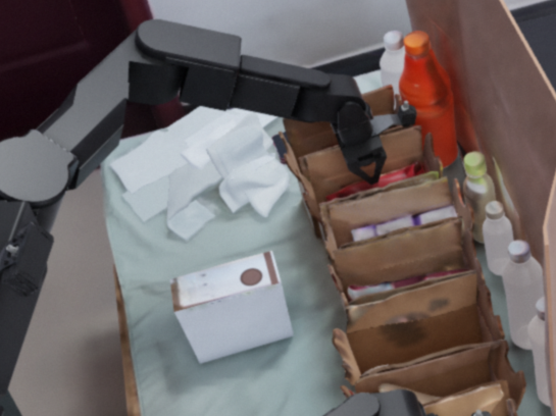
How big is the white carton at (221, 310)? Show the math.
Actual size ≈ 17.6 cm
Edge pixels: (179, 323), (283, 293)
Apparent size = √((283 - 179)² + (323 - 293)²) = 108 px
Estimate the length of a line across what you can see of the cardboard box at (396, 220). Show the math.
Actual size ≈ 24.7 cm
Edge pixels: (326, 232), (472, 209)
Apparent size = √((472 - 326)² + (232 - 209)²) = 148 px
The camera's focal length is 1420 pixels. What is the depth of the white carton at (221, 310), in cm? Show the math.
Distance from the camera = focal length · actual size / apparent size = 1420 · 17.6 / 108 = 231.4 cm
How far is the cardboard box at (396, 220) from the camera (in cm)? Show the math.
Distance from the camera = focal length · actual size / apparent size = 1420 · 24.7 / 148 = 237.0 cm
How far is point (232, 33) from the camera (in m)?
3.404
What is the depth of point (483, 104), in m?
2.377
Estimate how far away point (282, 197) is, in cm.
265.4
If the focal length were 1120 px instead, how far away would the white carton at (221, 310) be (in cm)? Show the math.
Distance from the camera = focal length · actual size / apparent size = 1120 · 17.6 / 108 = 182.5 cm
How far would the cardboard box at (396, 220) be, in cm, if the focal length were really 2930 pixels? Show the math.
Distance from the camera = focal length · actual size / apparent size = 2930 · 24.7 / 148 = 489.0 cm
